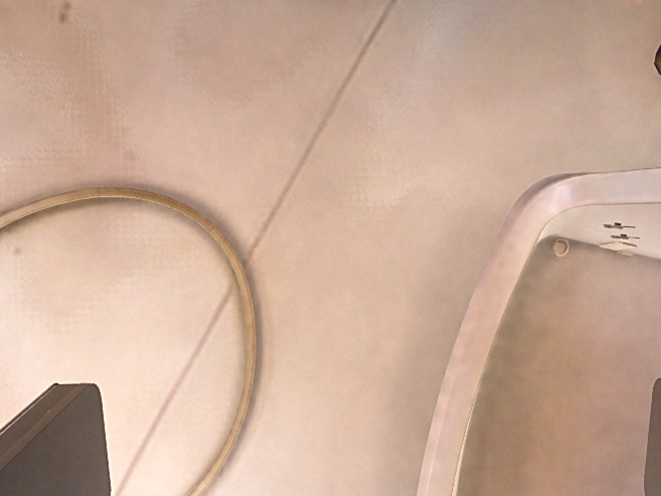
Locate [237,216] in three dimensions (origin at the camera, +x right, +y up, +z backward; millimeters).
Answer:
(-54, 17, -455)

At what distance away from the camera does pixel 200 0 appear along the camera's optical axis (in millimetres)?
445

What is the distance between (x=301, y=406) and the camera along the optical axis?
1.544 ft

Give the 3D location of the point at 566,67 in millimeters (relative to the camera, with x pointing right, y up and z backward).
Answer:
(160, 120, -514)

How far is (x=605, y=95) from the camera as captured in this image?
1.716 ft

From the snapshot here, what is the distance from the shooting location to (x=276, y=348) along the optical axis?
46.5 cm

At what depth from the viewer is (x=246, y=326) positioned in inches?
17.92

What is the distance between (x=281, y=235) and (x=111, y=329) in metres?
0.113

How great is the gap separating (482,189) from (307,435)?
0.198 metres

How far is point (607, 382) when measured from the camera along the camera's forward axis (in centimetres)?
51.7

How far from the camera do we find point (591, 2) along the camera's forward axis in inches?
20.33

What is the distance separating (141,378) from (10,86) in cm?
17.3

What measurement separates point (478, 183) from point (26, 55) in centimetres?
27.5

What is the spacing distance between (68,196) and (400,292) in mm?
206

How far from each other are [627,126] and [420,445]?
266mm

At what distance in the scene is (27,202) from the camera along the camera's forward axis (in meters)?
0.423

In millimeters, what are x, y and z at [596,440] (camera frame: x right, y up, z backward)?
(191, -138, -517)

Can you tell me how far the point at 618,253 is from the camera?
0.511 metres
